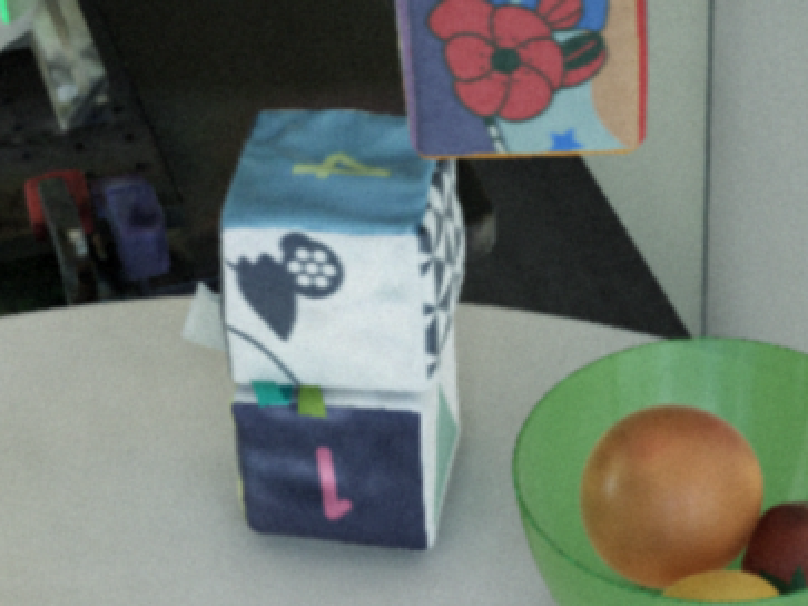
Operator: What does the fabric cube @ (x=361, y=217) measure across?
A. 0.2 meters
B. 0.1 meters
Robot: B
